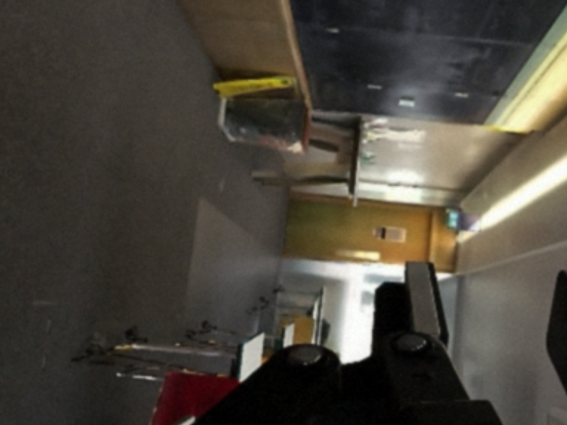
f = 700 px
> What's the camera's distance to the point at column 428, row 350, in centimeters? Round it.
approximately 12cm
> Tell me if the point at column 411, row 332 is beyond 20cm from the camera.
no
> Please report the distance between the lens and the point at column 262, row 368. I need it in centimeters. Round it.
approximately 11cm
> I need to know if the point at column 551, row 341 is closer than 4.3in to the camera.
no
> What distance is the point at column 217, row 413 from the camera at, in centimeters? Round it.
approximately 10cm
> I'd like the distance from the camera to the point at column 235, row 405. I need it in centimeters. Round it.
approximately 10cm
